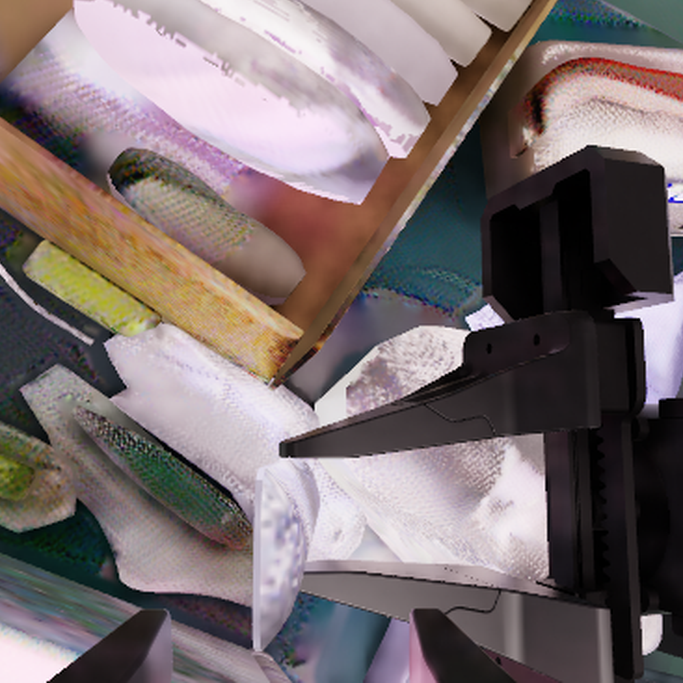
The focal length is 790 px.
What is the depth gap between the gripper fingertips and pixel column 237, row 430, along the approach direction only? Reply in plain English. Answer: Pixel column 237, row 430: 9.3 inches.
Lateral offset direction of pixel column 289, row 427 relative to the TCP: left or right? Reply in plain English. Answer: Left, no doubt.
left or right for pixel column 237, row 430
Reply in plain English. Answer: Hmm, left.
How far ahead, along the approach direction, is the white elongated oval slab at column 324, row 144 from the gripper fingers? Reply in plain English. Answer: 9.5 inches.
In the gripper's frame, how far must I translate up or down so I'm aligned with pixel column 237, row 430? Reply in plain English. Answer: Move 2.2 inches down.
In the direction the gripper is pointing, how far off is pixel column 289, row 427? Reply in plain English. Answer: Around 9.5 inches to go.
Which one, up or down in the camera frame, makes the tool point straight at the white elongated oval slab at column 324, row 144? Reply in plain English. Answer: Move up in the image.
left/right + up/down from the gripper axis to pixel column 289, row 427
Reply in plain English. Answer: Shift 0.5 inches left and 2.2 inches down.
